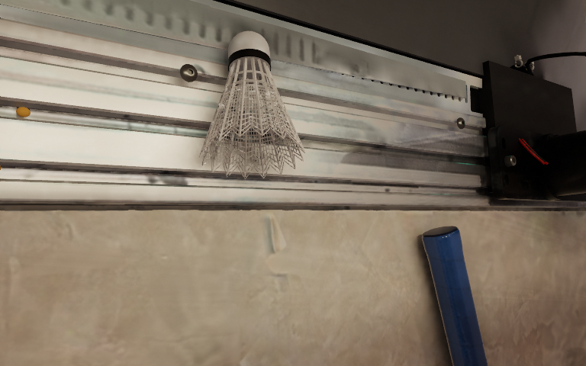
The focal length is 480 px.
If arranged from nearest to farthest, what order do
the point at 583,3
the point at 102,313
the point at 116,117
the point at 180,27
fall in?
the point at 102,313
the point at 116,117
the point at 180,27
the point at 583,3

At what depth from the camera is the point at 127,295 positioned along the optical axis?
250mm

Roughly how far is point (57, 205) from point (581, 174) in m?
0.456

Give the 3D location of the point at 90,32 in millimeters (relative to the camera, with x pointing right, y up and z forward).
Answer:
(-109, 81, 256)

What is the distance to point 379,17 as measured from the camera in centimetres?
39.5

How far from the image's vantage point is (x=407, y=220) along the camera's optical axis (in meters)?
0.388

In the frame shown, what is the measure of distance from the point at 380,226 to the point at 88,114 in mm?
221

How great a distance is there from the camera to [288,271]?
0.312 m

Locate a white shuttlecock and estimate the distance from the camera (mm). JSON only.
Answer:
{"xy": [250, 56], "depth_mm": 283}

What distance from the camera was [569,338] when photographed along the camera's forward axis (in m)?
0.522

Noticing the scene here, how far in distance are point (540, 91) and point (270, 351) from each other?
430 mm

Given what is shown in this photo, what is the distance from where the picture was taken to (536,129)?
518mm

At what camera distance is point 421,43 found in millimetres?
425

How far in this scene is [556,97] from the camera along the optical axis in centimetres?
55.7

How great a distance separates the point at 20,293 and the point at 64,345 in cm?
3.3

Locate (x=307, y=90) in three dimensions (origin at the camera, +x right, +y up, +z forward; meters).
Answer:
(0.010, 0.066, 0.341)

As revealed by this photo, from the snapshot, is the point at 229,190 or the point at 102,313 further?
the point at 229,190

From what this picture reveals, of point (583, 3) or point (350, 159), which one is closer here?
point (350, 159)

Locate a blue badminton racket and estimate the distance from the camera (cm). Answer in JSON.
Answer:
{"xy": [447, 241], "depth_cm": 37.1}
